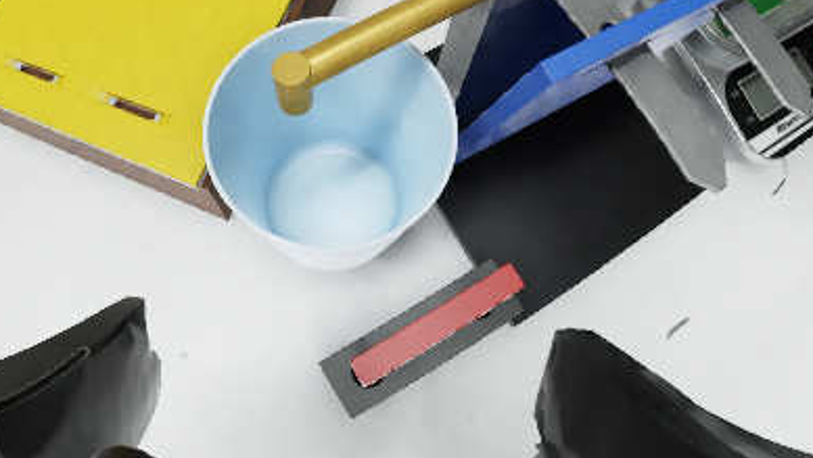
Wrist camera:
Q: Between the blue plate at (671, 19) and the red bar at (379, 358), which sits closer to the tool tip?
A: The red bar
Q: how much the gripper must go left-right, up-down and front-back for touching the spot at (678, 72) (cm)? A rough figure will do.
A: Right 16 centimeters, up 4 centimeters, forward 19 centimeters
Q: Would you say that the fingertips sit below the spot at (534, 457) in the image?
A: No
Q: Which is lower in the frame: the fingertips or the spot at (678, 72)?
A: The fingertips
